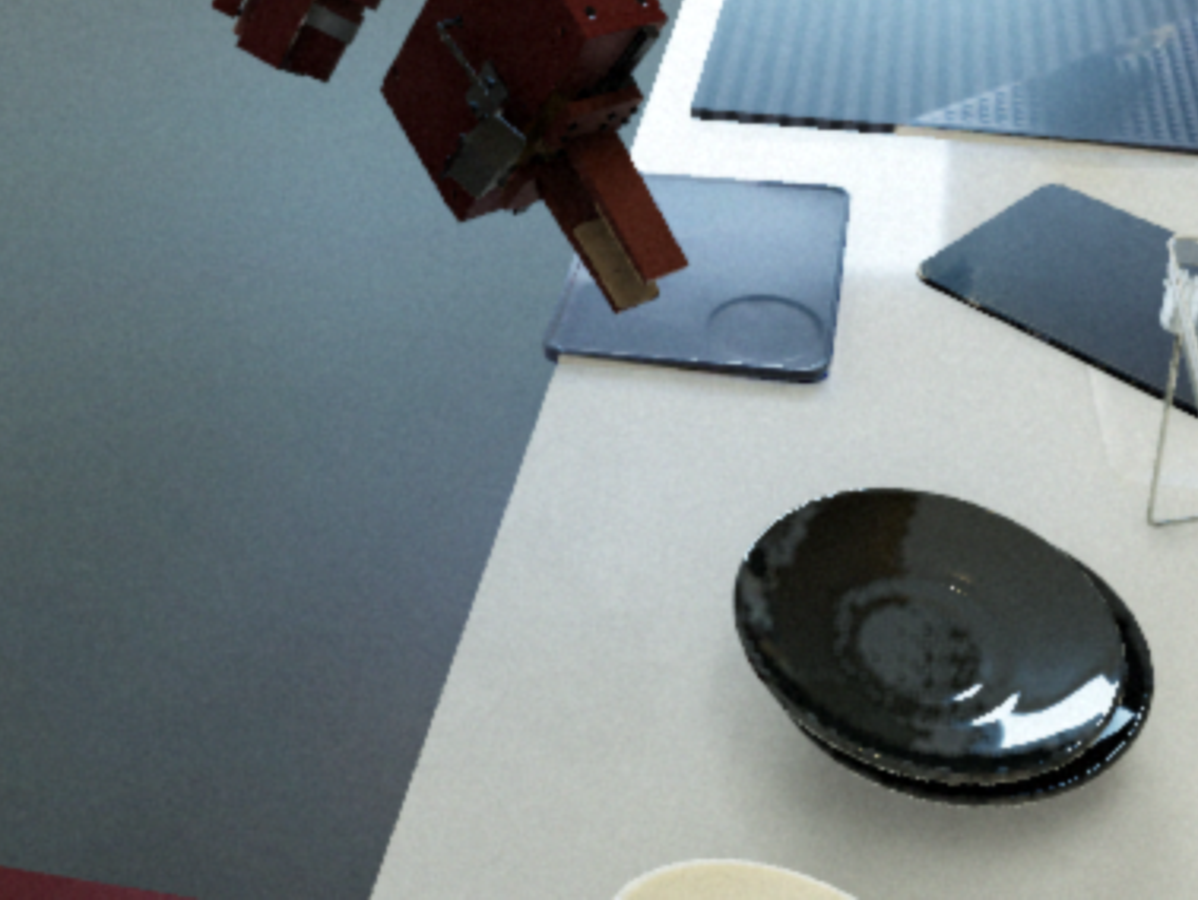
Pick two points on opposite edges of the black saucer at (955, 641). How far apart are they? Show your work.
Real span ≈ 15.2 cm
Edges: (741, 561), (1115, 710)
Span in pixels = √((1115 − 741)² + (710 − 561)²) = 403 px
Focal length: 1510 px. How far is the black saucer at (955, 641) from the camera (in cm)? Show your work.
Depth = focal length × real span ÷ span in pixels = 1510 × 15.2 ÷ 403 = 57.0 cm
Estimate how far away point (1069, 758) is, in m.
0.54
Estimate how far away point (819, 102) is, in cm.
99.6
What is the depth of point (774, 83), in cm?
101.5
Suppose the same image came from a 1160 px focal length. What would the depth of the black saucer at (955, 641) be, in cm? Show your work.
Depth = focal length × real span ÷ span in pixels = 1160 × 15.2 ÷ 403 = 43.8 cm
